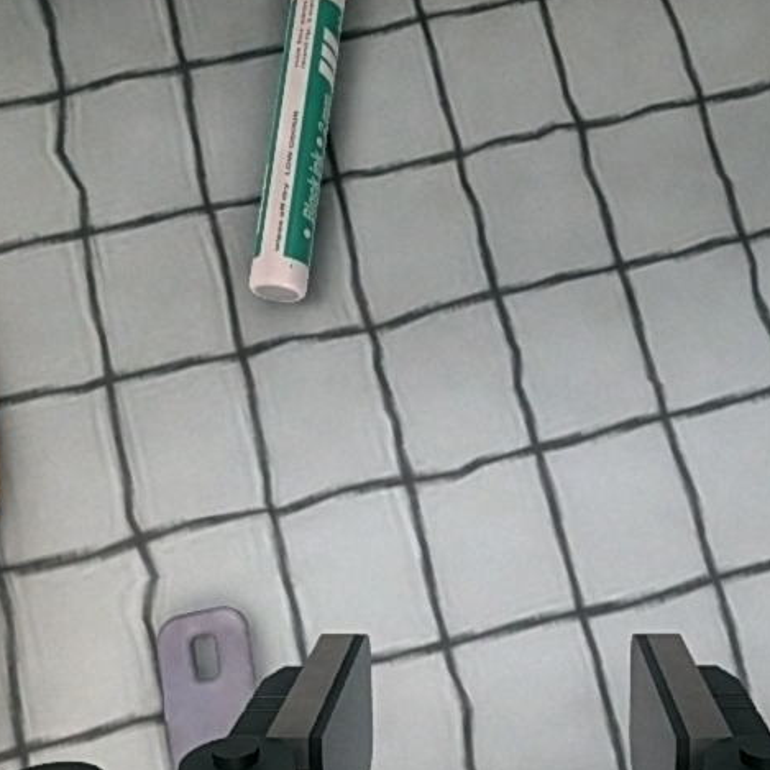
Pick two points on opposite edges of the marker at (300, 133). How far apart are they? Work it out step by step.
True span ~ 1.6 cm
Opposite edges: (272, 129), (326, 137)
Span in the image = sqrt((326 - 272)**2 + (137 - 129)**2) = 55 px
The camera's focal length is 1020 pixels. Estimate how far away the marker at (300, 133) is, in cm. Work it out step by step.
Depth = focal length * true span / span in the image = 1020 * 1.6 / 55 = 29.7 cm
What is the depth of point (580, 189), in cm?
31.1
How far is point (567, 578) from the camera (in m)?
0.283
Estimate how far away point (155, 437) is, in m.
0.291
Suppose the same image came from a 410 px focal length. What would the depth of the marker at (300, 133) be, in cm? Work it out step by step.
Depth = focal length * true span / span in the image = 410 * 1.6 / 55 = 11.9 cm
